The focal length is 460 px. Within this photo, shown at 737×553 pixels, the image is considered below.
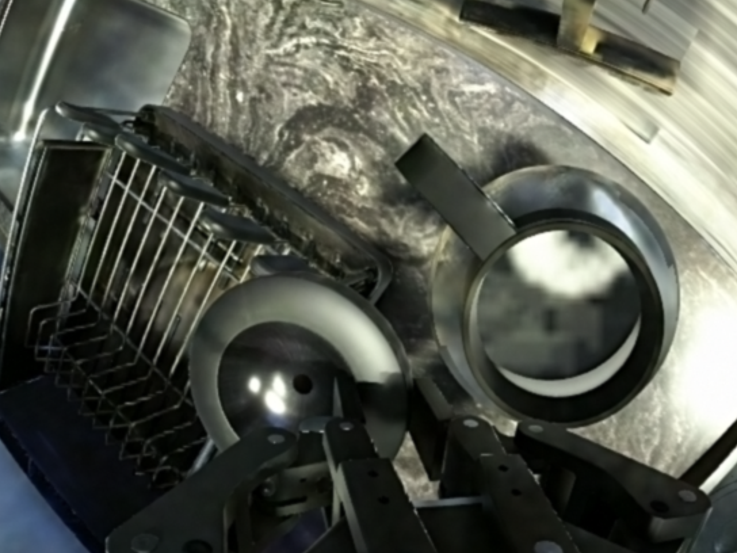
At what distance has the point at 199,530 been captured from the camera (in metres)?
0.072

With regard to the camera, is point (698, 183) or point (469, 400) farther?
point (698, 183)

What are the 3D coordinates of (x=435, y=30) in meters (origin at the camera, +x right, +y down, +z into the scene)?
(0.202, -0.686, 1.171)

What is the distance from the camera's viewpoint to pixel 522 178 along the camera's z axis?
0.254 m

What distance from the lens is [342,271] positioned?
0.394 m

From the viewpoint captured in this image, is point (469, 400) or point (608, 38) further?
point (608, 38)

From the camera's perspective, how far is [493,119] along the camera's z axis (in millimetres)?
354

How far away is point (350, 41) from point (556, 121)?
0.619 feet

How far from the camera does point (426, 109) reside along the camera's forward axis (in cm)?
37.1

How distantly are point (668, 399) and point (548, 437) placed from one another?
12.10 inches

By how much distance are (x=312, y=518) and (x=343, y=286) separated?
41.2cm

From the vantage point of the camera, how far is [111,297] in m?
0.501

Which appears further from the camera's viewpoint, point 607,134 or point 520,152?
point 607,134

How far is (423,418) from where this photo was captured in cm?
14.6

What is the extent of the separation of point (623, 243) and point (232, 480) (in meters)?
0.185

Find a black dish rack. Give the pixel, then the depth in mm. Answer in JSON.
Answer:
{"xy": [239, 224], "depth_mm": 283}

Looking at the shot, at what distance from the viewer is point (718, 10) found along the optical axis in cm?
88.6

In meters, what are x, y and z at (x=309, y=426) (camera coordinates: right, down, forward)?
(-0.017, 0.043, 0.128)

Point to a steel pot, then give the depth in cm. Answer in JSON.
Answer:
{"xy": [564, 342], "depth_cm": 34.1}
